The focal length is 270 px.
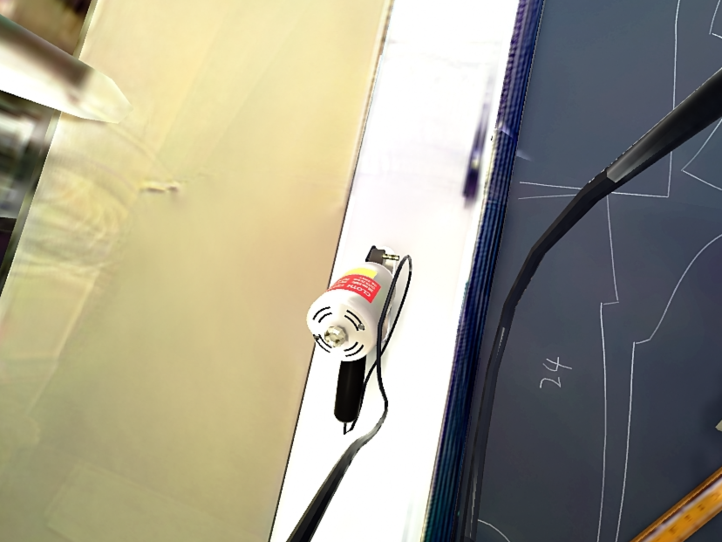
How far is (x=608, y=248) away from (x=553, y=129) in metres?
0.223

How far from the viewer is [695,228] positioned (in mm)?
344

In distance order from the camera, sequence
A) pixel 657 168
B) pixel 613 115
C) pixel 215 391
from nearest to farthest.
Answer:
pixel 657 168 → pixel 613 115 → pixel 215 391

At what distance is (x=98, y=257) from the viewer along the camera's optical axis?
69.0 cm

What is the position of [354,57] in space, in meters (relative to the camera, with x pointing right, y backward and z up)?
(-0.002, -0.563, 0.451)

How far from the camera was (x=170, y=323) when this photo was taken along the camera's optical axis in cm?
61.1

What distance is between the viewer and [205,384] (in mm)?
569

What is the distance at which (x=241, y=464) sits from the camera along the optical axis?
52.7cm

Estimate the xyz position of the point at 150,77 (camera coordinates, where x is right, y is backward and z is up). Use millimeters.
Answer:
(-497, -719, 474)

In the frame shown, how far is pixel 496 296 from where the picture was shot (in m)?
0.425

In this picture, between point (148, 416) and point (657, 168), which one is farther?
point (148, 416)

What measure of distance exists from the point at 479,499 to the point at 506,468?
43.9 centimetres

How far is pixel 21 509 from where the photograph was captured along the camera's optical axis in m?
0.660

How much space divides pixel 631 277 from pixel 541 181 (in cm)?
20.4

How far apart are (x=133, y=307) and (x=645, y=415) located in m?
0.960

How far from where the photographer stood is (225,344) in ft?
1.862

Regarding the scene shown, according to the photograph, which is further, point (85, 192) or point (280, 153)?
point (85, 192)
